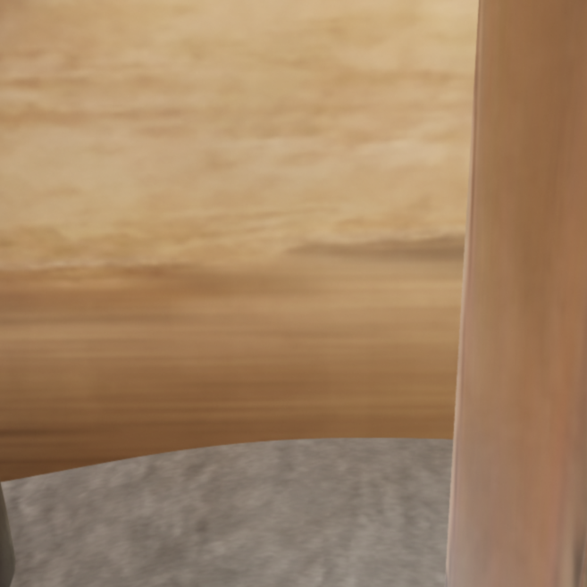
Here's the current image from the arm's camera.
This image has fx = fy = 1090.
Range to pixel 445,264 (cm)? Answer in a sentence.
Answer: Seen from the camera, pixel 445,264 lies at a depth of 78.0 centimetres.
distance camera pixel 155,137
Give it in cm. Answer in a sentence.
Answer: In camera coordinates, pixel 155,137 has a depth of 74.1 centimetres.
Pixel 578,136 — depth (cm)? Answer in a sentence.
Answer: Seen from the camera, pixel 578,136 lies at a depth of 11.6 centimetres.
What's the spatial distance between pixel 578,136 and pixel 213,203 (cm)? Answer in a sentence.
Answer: The Euclidean distance from pixel 578,136 to pixel 213,203 measures 65.3 centimetres.
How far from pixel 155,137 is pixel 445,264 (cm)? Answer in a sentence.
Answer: The direct distance between pixel 445,264 and pixel 155,137 works out to 22.2 centimetres.
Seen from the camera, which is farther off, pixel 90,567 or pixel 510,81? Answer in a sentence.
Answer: For pixel 90,567 versus pixel 510,81, the deeper object is pixel 90,567.
